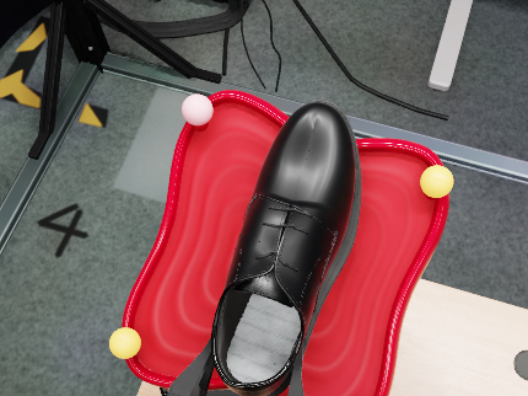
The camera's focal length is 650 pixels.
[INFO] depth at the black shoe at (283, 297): 55.3 centimeters.
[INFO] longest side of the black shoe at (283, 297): 27.1 centimeters.
